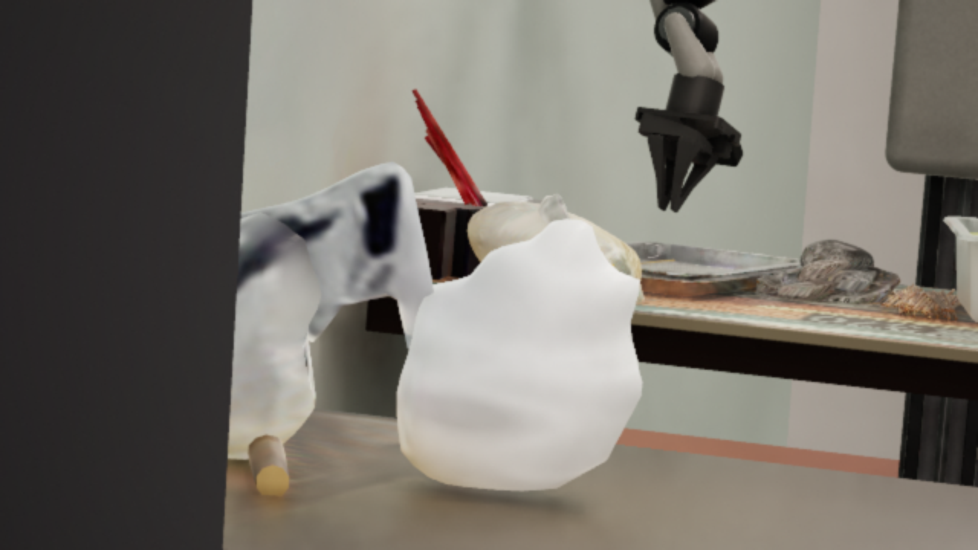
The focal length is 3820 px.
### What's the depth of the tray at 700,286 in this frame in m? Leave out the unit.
3.87

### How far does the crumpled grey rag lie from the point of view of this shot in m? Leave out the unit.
3.98

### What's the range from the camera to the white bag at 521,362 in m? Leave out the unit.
2.41

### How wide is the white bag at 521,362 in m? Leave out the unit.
0.15

